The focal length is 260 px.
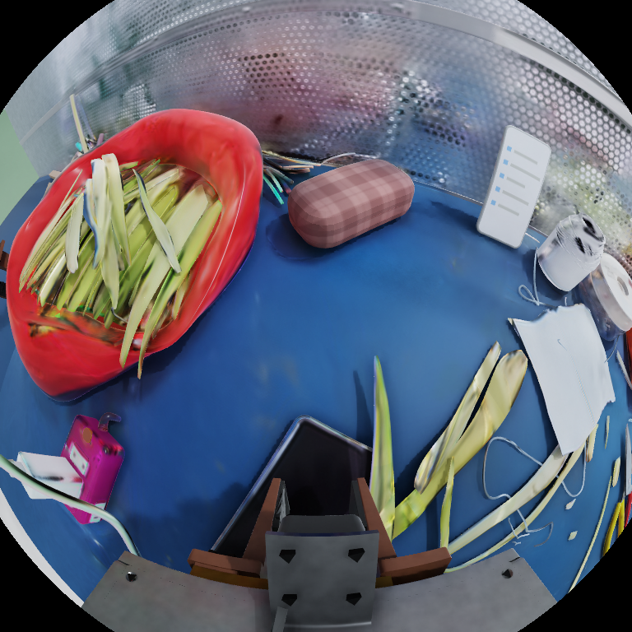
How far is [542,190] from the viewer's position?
0.231m

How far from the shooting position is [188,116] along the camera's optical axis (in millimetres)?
246

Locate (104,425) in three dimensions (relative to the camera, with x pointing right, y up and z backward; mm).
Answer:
(-193, -100, -164)

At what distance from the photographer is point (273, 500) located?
0.336ft

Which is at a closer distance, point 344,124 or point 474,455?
point 474,455

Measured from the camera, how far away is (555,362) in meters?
0.193

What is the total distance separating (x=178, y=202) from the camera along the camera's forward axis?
0.862ft

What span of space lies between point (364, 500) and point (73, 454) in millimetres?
250

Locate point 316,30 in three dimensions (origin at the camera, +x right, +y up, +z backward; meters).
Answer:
(0.000, 0.330, -0.165)

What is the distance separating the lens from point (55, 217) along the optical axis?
0.626 feet

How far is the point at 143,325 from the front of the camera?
19.1cm

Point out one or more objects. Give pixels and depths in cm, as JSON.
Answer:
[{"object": "phone", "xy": [512, 186], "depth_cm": 22.3}, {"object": "white paper sheet", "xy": [586, 386], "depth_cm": 17.3}, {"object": "white thread spool", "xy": [566, 260], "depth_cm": 20.3}, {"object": "palm leaf", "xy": [151, 279], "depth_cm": 19.0}]

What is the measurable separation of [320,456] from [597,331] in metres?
0.383

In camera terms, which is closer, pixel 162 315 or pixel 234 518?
pixel 234 518

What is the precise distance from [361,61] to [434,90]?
9.2 cm

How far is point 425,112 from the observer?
0.225 m

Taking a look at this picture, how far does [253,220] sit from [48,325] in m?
0.227

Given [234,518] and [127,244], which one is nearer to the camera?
[234,518]
